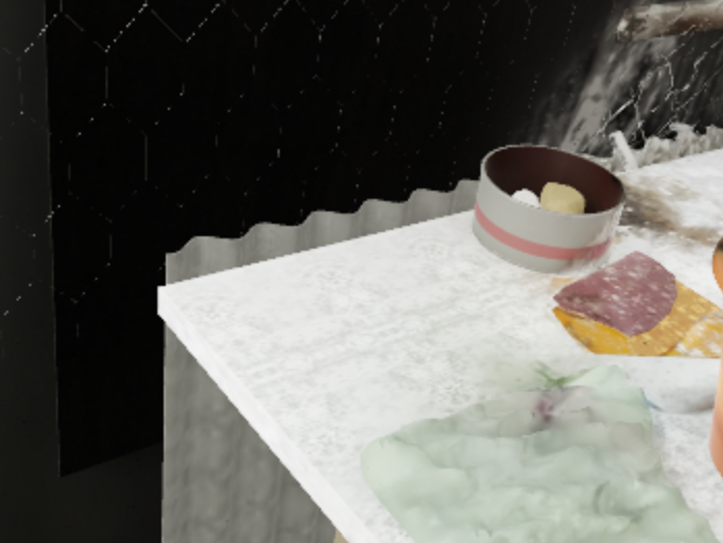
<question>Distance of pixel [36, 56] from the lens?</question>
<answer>roughly 1139 mm</answer>
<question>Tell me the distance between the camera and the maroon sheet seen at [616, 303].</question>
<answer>roughly 1028 mm</answer>
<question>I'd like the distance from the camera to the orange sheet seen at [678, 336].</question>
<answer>roughly 994 mm</answer>
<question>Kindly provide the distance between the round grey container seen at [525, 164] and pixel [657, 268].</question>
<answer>roughly 207 mm</answer>
